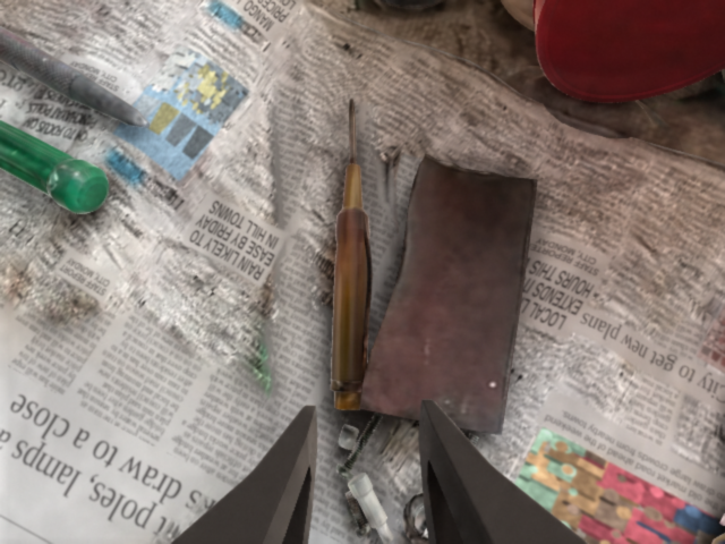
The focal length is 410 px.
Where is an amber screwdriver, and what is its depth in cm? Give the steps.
Location: (350, 379)
Edge pixels: (336, 254), (371, 255)
Size in the image = √((371 − 336)² + (255 − 254)²) = 35 px
True size ≈ 1.3 cm
Depth = focal length × true size ÷ size in the image = 410 × 1.3 ÷ 35 = 15.2 cm
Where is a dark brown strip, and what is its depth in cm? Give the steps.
Location: (423, 350)
Edge pixels: (395, 282), (520, 305)
Size in the image = √((520 − 395)² + (305 − 282)²) = 127 px
True size ≈ 4.9 cm
Depth = focal length × true size ÷ size in the image = 410 × 4.9 ÷ 127 = 15.8 cm
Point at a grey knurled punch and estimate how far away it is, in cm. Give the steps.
Location: (36, 67)
Edge pixels: (63, 96), (78, 70)
Size in the image = √((78 − 63)² + (96 − 70)²) = 30 px
True size ≈ 1.2 cm
Depth = focal length × true size ÷ size in the image = 410 × 1.2 ÷ 30 = 16.4 cm
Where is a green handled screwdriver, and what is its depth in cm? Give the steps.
Location: (78, 196)
Edge pixels: (38, 190), (58, 149)
Size in the image = √((58 − 38)² + (190 − 149)²) = 46 px
True size ≈ 1.8 cm
Depth = focal length × true size ÷ size in the image = 410 × 1.8 ÷ 46 = 16.0 cm
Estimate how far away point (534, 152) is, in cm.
17.8
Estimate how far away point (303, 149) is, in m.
0.177
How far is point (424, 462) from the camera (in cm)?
10.2
